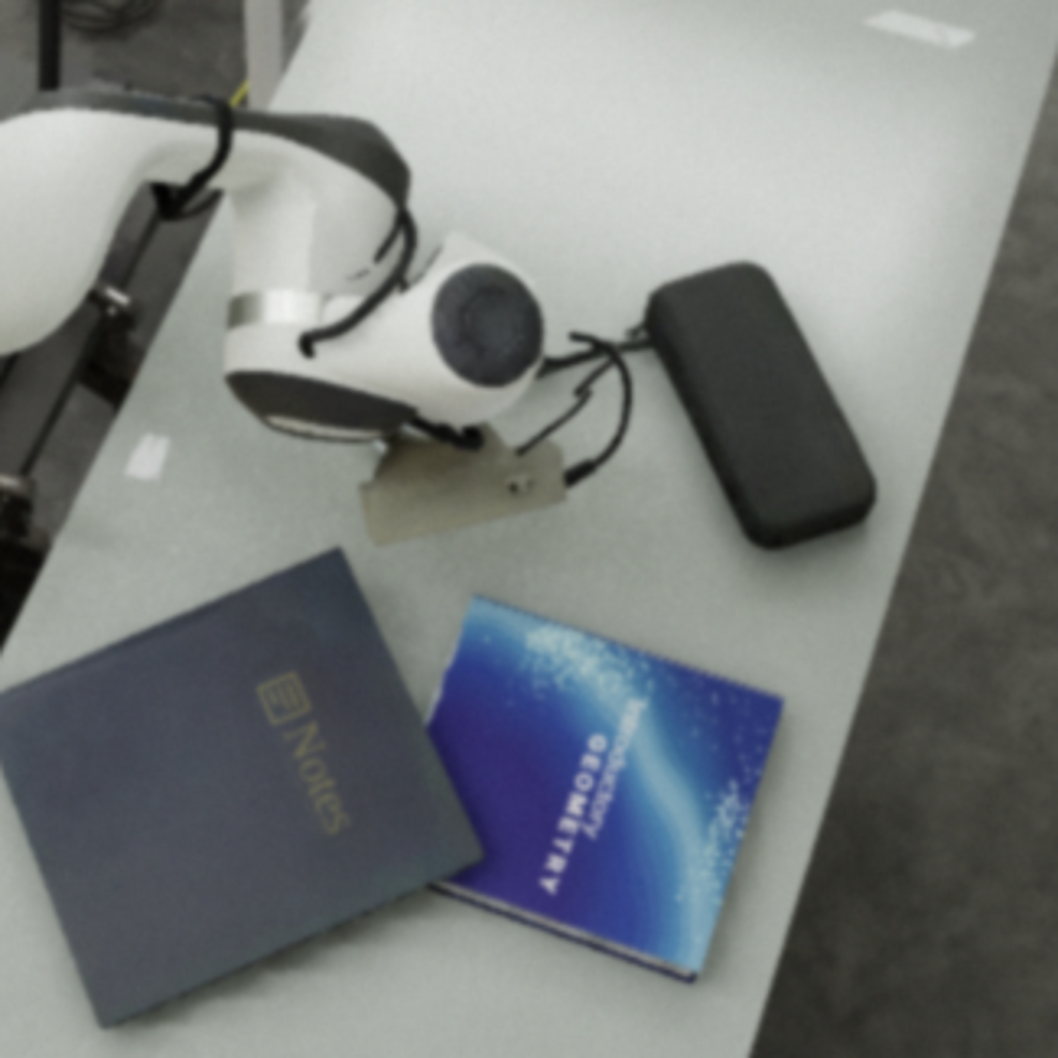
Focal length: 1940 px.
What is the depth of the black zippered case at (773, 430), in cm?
153.3
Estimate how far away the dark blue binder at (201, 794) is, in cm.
133.9
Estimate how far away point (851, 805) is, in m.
2.15
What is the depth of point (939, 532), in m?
2.28
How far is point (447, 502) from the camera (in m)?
1.23
